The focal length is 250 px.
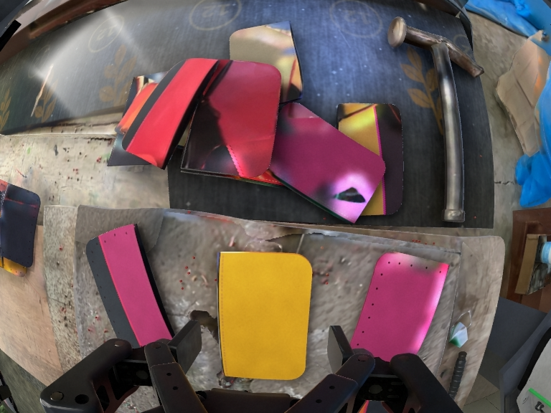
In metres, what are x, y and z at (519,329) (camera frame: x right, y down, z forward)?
(0.469, 0.236, 0.265)

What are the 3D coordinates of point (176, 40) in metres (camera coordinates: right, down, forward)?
(-0.124, -0.207, 0.244)

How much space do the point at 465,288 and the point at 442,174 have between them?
128 mm

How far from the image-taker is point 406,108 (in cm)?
23.1

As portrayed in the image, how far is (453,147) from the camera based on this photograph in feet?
0.674

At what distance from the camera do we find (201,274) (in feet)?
0.609

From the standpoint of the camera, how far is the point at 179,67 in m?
0.215

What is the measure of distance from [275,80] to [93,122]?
23.4 centimetres

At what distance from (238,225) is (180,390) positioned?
0.133 metres

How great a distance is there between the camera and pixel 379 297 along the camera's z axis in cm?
17.6

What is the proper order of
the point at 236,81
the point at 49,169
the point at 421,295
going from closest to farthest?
1. the point at 421,295
2. the point at 236,81
3. the point at 49,169

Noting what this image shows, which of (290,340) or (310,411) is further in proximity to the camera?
(290,340)

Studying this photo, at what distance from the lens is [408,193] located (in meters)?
0.227

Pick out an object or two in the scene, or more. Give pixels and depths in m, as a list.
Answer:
- flat leather panel [117,285]: 0.181 m
- yellow leather panel [266,320]: 0.176 m
- steel hammer [453,166]: 0.206 m

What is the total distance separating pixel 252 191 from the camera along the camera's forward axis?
0.232 meters

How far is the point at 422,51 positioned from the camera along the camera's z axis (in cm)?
23.3

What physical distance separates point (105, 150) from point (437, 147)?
394mm

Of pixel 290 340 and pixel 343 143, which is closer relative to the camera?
pixel 290 340
